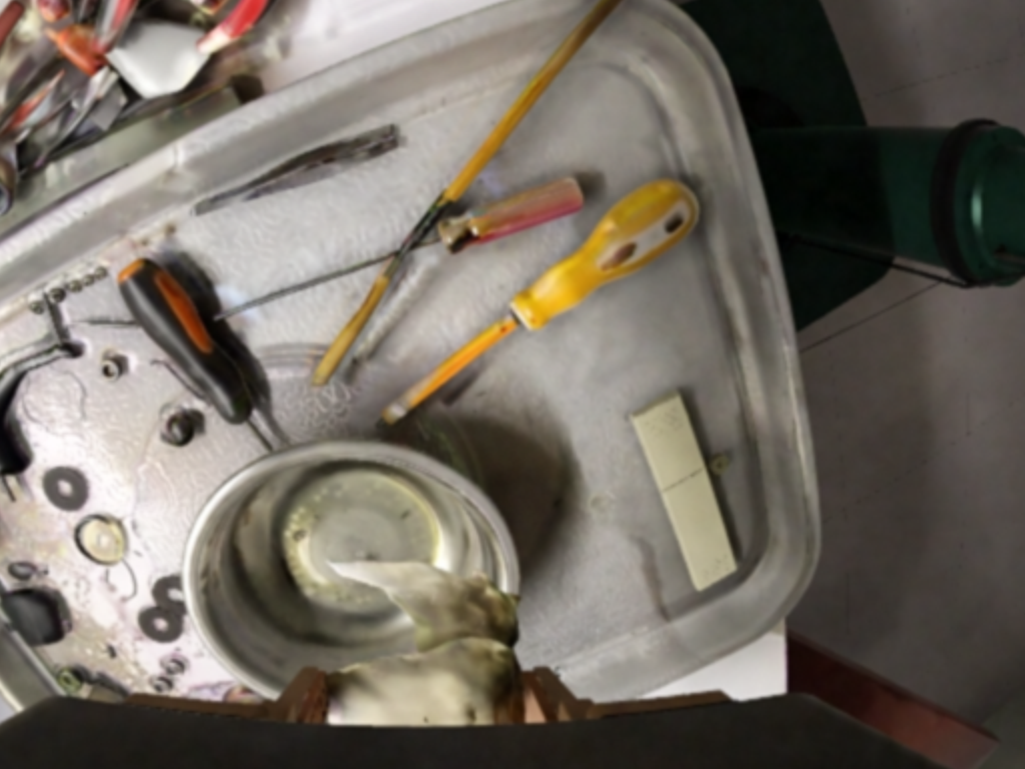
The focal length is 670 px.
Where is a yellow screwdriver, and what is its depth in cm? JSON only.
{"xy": [641, 229], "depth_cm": 24.5}
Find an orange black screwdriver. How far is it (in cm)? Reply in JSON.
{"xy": [223, 385], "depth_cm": 26.5}
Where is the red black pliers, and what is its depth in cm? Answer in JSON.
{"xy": [153, 59], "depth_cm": 22.5}
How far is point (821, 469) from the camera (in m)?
1.251
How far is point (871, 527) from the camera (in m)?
1.322
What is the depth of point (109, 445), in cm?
28.3
